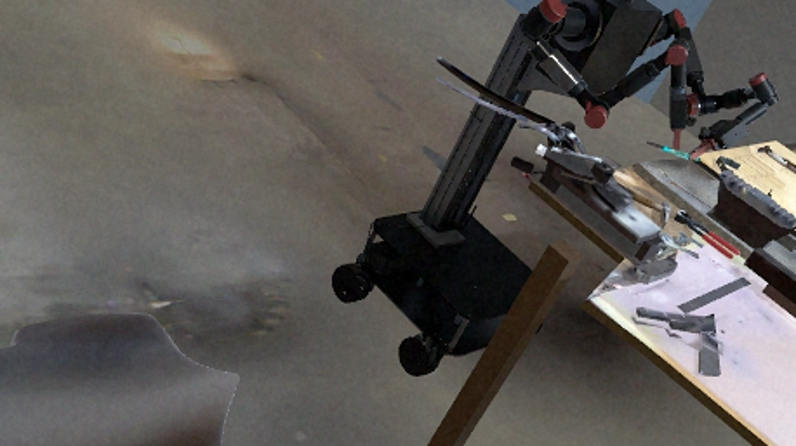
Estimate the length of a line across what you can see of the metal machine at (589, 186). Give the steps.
Real size ≈ 55.0 cm
Endpoints: (521, 123), (677, 268)
Size in pixels = √((677 − 521)² + (268 − 123)²) = 213 px
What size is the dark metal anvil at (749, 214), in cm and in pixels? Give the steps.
Real size ≈ 22.5 cm
Endpoints: (718, 191), (781, 237)
Size in pixels = √((781 − 718)² + (237 − 191)²) = 78 px
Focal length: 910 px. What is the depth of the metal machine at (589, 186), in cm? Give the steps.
Distance from the camera = focal length × real size ÷ size in pixels = 910 × 55.0 ÷ 213 = 235.0 cm
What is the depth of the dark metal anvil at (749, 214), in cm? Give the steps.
Distance from the camera = focal length × real size ÷ size in pixels = 910 × 22.5 ÷ 78 = 262.5 cm
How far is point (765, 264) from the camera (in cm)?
246.0
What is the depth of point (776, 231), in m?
2.623
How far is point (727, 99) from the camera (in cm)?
292.3
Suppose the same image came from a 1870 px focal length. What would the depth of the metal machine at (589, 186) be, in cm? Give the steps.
Distance from the camera = focal length × real size ÷ size in pixels = 1870 × 55.0 ÷ 213 = 482.9 cm
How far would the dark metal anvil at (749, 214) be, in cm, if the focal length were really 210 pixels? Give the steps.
Distance from the camera = focal length × real size ÷ size in pixels = 210 × 22.5 ÷ 78 = 60.6 cm
